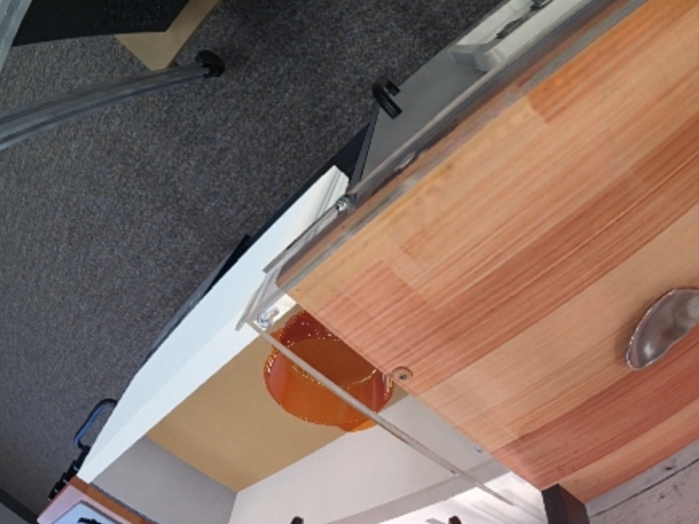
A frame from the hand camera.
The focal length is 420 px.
Prompt: Compute the depth of the spoon at x=662, y=314 in camera coordinates. No need to be exact.
Response: 5 inches

Prompt: how far is the surface at x=89, y=346 from the spoon at x=662, y=314 in real life
No need to be exact.
Response: 47 inches

Prompt: So how far away from us is the surface at x=42, y=82 in this picture? No need to be exact.
Response: 24 inches

Prompt: Tell me the distance between the camera and the surface at x=325, y=29. No need to be exact.
Response: 22 inches

Prompt: In this image, which is closer: the surface at x=73, y=290 or the surface at x=66, y=391?
Response: the surface at x=73, y=290

